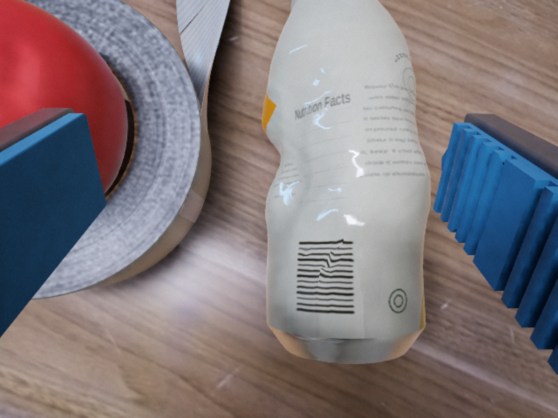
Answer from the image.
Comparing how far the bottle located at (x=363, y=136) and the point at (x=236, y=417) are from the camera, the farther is the point at (x=236, y=417).
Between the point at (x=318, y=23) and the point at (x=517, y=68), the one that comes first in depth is the point at (x=318, y=23).
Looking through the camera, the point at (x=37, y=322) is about 189 millimetres away.
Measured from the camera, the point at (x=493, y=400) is 204 millimetres away.
